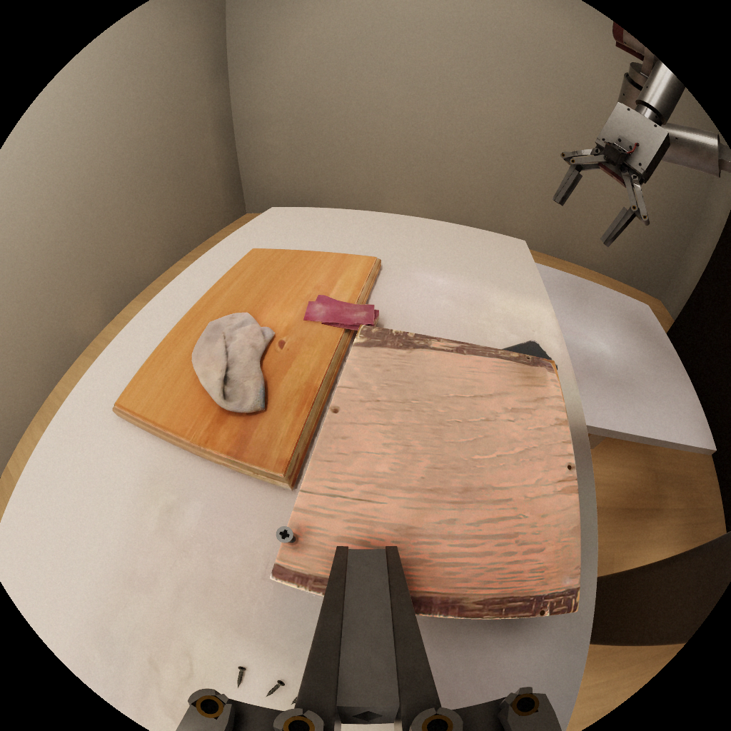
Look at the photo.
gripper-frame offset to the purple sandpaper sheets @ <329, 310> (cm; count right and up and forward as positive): -5.2, +12.2, +33.2
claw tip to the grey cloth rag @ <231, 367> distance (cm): 29.2
